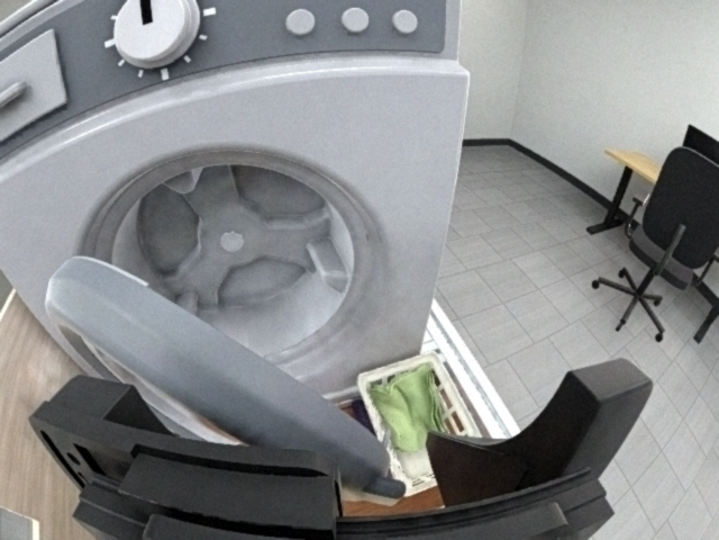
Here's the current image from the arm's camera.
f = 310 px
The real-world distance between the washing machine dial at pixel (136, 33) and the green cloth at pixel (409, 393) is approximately 401 millimeters.
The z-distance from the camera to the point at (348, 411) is 374 millimeters.
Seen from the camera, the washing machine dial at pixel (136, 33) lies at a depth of 90 millimeters.
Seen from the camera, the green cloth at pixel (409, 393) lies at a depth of 349 millimeters.
